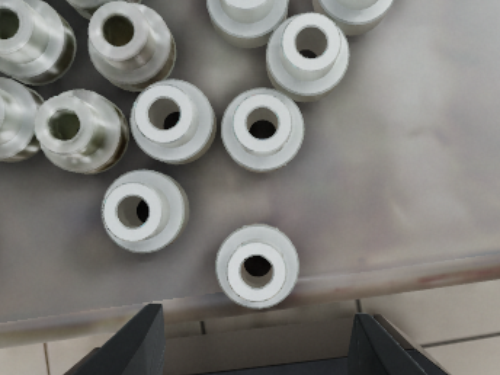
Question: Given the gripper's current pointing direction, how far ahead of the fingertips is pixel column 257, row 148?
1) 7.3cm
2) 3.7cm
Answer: 1) 7.3cm

